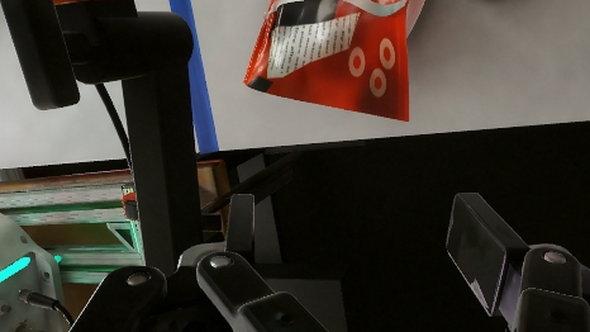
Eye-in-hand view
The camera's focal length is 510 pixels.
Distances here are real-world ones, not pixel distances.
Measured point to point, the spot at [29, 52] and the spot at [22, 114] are fifty-one centimetres apart.
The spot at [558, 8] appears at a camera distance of thirty-seven centimetres.
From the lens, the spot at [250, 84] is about thirty-eight centimetres away.
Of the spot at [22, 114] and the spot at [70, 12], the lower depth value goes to the spot at [70, 12].
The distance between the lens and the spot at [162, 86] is twenty centimetres.
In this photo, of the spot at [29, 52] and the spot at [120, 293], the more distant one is the spot at [29, 52].
